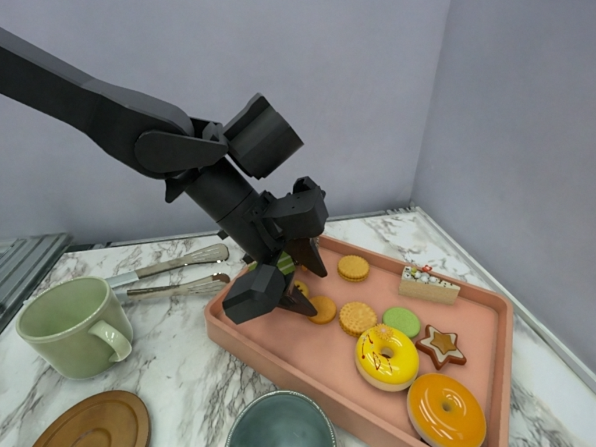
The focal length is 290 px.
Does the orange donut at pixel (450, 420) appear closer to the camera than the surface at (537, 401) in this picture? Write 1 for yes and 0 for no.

1

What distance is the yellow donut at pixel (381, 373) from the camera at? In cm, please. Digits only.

28.5

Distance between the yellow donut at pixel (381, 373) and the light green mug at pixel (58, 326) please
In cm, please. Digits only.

38.6

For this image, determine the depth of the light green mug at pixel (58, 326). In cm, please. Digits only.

35.2

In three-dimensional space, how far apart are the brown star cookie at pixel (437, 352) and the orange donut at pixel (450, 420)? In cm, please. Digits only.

7.7

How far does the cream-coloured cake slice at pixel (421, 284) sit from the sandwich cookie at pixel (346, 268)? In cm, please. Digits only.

10.5

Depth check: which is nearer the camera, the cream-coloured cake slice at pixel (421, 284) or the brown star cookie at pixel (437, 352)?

brown star cookie

